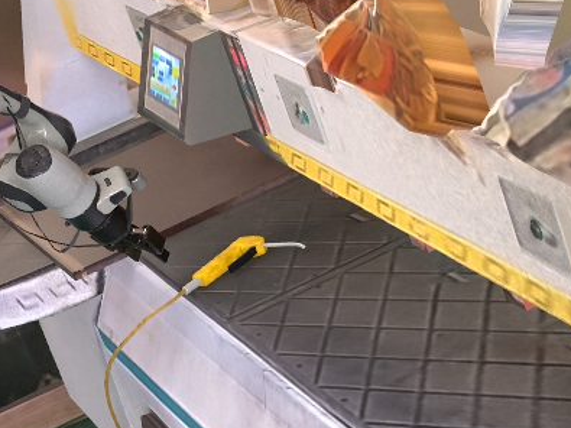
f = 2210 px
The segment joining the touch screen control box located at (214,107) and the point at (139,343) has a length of 0.60 m.
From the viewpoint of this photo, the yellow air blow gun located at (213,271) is 4.00 m away.
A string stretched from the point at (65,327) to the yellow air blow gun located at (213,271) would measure 0.91 m.
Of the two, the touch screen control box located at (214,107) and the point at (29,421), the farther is the point at (29,421).
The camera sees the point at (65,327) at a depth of 4.83 m.
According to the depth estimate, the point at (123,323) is 4.28 m from the camera.
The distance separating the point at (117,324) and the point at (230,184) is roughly 0.36 m.
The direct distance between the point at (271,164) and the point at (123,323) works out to 0.45 m.
